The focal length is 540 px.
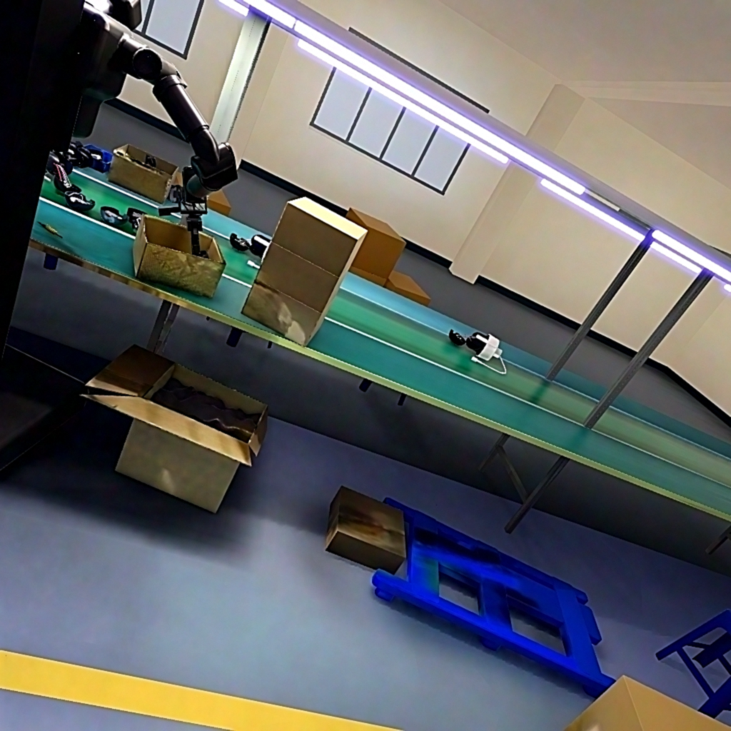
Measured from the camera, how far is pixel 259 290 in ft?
6.623

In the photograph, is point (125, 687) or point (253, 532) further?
point (253, 532)

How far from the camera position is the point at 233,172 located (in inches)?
70.20

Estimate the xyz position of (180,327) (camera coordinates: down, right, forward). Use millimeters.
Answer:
(-243, -1173, 3406)

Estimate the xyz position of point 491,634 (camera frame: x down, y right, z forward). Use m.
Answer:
(1.137, 0.533, 2.267)

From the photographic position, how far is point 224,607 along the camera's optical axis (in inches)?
74.30

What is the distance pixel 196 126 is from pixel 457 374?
1595 mm

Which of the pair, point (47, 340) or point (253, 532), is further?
point (47, 340)

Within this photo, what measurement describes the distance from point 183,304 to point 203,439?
501 millimetres

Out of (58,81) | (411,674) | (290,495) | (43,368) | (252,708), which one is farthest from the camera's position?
(290,495)

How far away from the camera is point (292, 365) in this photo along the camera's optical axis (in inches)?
144.55

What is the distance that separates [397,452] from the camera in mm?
3344

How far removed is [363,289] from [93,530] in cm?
186.1

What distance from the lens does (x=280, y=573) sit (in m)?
2.129

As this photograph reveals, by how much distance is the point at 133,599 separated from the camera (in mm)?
1760

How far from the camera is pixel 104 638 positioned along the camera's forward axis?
161.5 cm

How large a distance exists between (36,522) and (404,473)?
6.284ft
